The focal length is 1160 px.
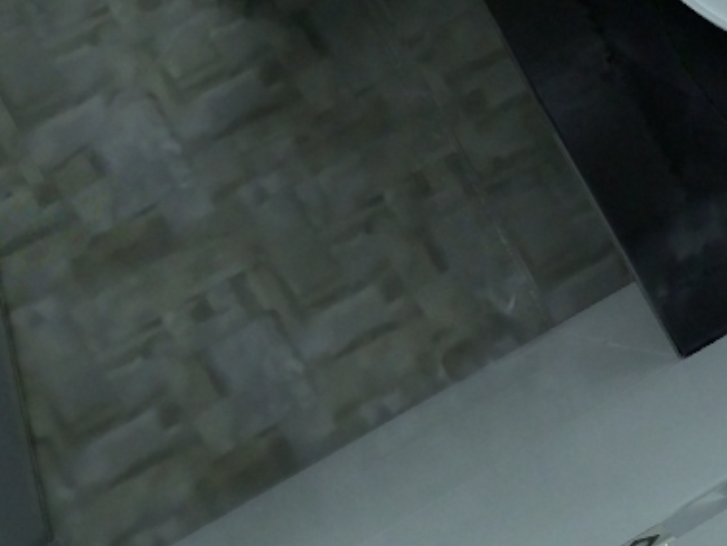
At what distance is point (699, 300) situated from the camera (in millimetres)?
1142

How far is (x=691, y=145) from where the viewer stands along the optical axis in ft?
3.740

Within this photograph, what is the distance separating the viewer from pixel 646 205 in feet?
3.748

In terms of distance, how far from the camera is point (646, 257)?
1143 millimetres
